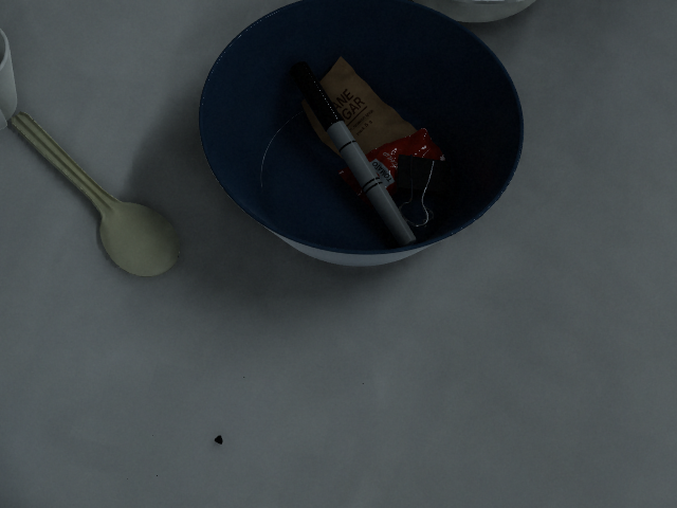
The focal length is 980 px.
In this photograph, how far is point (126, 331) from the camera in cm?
53.2

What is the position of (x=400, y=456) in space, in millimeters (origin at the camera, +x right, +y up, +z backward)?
(32, -104, -502)

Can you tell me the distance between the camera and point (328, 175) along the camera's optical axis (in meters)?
0.58

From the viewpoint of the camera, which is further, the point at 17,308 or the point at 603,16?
the point at 603,16

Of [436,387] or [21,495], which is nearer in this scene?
[21,495]

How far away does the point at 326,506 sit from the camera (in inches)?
19.23

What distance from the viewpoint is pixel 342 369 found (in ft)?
1.72

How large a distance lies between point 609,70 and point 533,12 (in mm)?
67

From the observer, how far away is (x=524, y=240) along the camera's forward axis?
569 mm

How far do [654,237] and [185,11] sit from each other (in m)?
0.33

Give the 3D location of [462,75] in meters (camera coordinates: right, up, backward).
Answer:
(0.073, 0.104, -0.573)

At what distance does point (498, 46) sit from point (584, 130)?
83 millimetres

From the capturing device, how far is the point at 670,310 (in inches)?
21.61

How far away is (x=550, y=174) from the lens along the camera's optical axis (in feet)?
1.94

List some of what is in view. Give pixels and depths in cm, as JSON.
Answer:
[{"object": "binder clip", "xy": [437, 178], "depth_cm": 57.6}, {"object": "felt pen", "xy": [346, 142], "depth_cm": 56.4}, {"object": "utensil", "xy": [130, 239], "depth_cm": 55.1}]

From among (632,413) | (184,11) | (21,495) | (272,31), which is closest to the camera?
(21,495)

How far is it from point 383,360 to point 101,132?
0.22 metres

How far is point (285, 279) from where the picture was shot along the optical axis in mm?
551
